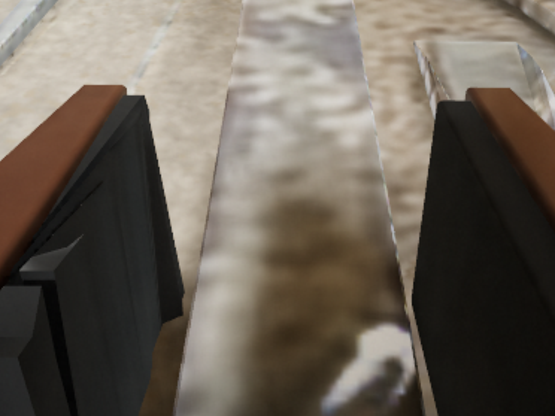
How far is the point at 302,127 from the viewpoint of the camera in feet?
0.323

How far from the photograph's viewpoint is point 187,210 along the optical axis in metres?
0.127

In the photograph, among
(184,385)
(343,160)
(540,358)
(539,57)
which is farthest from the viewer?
(539,57)

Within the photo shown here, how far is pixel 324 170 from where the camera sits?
91 millimetres

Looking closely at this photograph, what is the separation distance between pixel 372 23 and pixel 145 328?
0.468 feet

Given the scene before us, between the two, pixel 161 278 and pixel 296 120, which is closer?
pixel 161 278

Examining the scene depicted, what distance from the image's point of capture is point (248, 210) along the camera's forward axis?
86 millimetres

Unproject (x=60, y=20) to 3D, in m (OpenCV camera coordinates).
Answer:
(-0.063, -0.055, 0.184)

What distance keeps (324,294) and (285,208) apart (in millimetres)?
15

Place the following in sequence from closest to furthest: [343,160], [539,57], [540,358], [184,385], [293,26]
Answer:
[540,358] < [184,385] < [343,160] < [293,26] < [539,57]

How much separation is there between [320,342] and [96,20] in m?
0.144

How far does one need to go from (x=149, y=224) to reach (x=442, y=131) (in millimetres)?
30

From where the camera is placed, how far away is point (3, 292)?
0.034m

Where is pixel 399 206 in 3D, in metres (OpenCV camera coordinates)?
(0.025, 0.000, 0.128)

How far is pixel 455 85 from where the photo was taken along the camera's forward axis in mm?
154

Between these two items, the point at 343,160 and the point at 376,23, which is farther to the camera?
the point at 376,23

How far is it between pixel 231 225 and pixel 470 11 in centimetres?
13.6

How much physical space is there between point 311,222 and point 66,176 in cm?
4.3

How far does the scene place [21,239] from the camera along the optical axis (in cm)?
3.9

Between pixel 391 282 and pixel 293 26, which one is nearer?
pixel 391 282

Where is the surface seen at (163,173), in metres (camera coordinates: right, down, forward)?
(-0.024, -0.007, 0.135)

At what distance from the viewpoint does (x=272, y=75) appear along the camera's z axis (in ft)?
0.356

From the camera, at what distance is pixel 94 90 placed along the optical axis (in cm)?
6.1
